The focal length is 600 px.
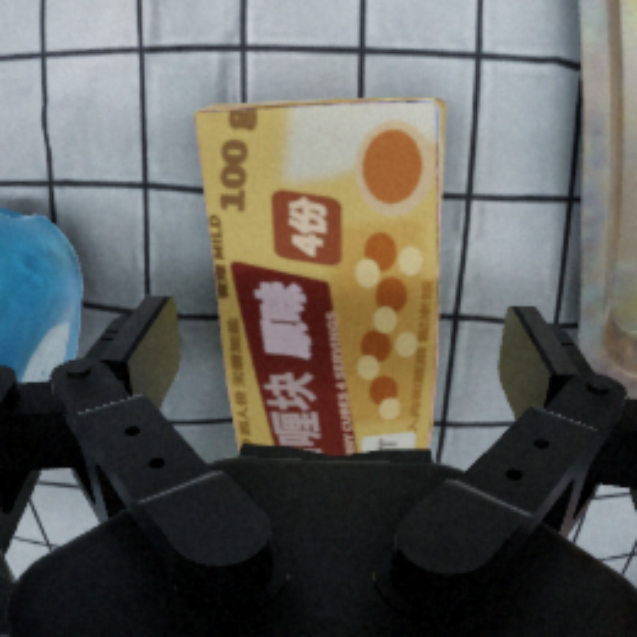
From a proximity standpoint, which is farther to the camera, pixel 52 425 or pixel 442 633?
pixel 52 425

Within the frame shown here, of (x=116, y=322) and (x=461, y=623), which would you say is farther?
(x=116, y=322)

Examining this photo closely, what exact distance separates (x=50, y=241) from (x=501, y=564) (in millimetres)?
170

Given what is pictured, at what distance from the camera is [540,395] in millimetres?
121

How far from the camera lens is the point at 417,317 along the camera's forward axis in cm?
19.0

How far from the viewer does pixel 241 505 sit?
0.07 metres

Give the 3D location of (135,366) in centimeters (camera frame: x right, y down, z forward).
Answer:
(-3.9, 1.1, 12.4)

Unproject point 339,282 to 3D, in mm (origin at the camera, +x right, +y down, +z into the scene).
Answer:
(6, -11, 187)

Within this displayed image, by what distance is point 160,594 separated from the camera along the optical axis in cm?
6.8

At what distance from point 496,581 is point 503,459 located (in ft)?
0.06

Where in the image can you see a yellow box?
[297,189]

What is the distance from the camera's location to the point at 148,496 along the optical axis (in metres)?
0.07

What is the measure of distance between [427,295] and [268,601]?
0.437 feet

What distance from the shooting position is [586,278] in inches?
7.39

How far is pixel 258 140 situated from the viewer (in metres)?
0.17

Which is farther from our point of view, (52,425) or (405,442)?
(405,442)

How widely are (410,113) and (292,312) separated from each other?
7.2 cm

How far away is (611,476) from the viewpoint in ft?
0.35
